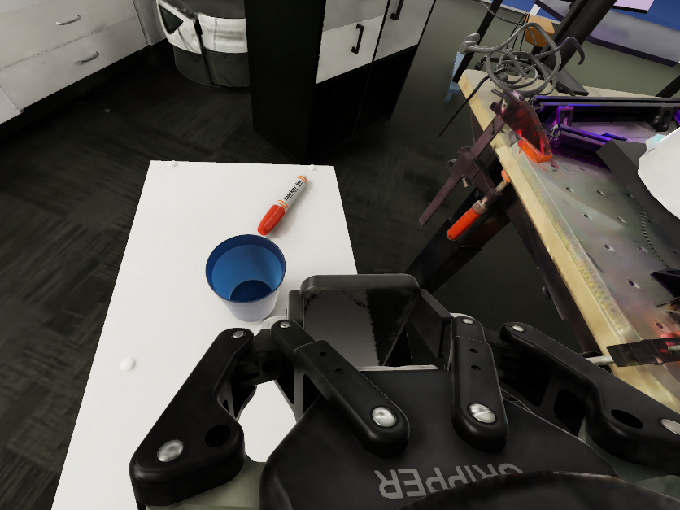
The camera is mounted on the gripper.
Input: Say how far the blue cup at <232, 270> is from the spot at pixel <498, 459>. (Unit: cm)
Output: 29.0 cm.
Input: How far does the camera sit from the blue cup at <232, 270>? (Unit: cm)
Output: 30.6 cm.
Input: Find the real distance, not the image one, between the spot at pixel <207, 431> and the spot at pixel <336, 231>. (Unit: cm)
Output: 35.8 cm.
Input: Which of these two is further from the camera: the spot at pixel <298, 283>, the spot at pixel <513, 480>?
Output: The spot at pixel <298, 283>.
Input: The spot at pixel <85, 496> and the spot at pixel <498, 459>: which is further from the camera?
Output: The spot at pixel <85, 496>.
